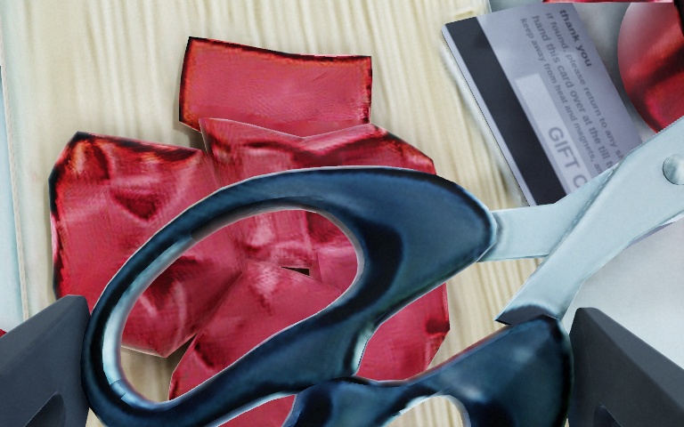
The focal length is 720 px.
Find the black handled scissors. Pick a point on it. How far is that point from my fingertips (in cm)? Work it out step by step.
Where the fingertips would meet: pixel (331, 331), depth ≈ 11.3 cm
Black handled scissors: pixel (391, 221), depth ≈ 11.1 cm
Forward = object depth - fingertip depth = 11.1 - 11.3 = -0.2 cm
Right of the fingertips ≈ 0.9 cm
Down from the fingertips ≈ -1.7 cm
Total distance = sqrt(forward^2 + right^2 + down^2) = sqrt((-0.2)^2 + 0.9^2 + (-1.7)^2) = 1.9 cm
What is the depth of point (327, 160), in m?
0.20
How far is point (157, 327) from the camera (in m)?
0.19
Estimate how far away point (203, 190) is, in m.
0.20
